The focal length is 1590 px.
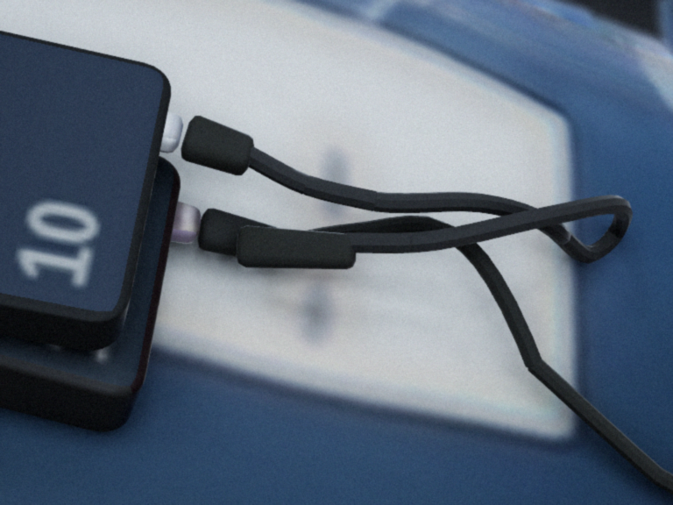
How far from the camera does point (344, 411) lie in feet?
1.180

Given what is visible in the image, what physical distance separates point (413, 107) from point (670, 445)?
10.8 cm

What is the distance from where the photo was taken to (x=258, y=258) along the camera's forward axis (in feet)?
1.166

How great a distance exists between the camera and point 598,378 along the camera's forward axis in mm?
385

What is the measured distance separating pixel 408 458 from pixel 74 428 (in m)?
0.075

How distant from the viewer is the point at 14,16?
389 millimetres

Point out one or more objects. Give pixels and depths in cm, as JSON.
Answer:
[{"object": "power bank cable", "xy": [517, 218], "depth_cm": 35.3}]

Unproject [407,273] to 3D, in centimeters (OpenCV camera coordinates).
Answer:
(1.7, 0.5, 38.5)

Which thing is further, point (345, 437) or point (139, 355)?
point (345, 437)

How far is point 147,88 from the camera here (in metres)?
0.352

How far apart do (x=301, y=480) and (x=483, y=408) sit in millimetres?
50

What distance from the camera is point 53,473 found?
0.328 metres

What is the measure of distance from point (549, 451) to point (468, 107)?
0.100 m

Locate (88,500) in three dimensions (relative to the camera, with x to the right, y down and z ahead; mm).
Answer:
(-51, 51, 327)

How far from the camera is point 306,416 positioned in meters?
0.356

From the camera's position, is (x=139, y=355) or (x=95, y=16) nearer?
(x=139, y=355)

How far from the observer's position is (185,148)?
350mm

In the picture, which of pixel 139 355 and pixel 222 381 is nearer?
pixel 139 355
